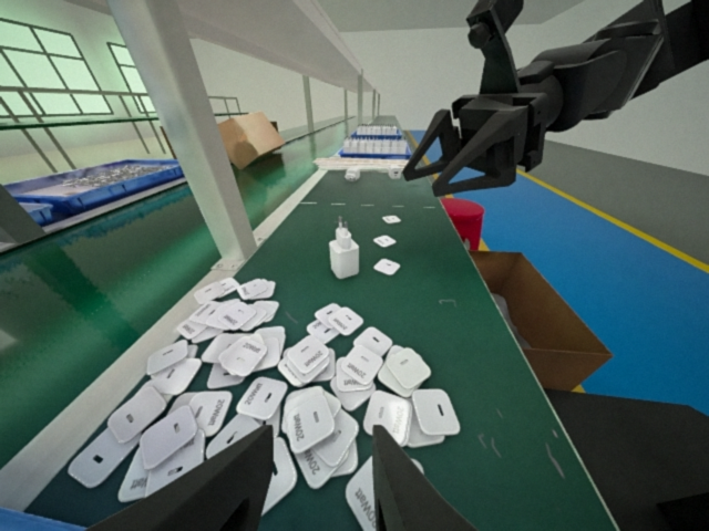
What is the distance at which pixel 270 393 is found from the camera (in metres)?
0.18

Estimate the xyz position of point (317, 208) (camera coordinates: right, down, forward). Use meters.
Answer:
(-0.087, -0.134, 0.518)

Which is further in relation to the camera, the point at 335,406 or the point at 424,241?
the point at 424,241

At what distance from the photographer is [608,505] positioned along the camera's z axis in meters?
0.47

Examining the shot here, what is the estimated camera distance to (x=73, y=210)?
1.617ft

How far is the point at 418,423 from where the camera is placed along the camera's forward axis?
16.3 centimetres

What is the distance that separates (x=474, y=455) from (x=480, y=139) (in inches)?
9.62

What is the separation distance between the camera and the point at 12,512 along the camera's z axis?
0.368ft

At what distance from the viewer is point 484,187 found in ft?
0.72

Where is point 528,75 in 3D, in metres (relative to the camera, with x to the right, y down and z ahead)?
(0.161, -0.176, 0.204)

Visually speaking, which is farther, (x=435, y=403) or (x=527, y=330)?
(x=527, y=330)

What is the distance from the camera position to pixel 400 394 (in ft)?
0.59

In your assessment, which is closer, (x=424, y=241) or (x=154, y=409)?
(x=154, y=409)

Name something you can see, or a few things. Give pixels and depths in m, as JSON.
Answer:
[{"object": "brown cardboard box", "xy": [527, 298], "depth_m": 0.898}, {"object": "loose white face plate", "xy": [432, 426], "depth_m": 0.162}]

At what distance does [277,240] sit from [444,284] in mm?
286

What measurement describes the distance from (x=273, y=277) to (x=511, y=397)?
0.29 m

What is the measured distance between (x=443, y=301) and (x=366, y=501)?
198 millimetres

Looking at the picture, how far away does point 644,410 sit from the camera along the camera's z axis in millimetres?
617
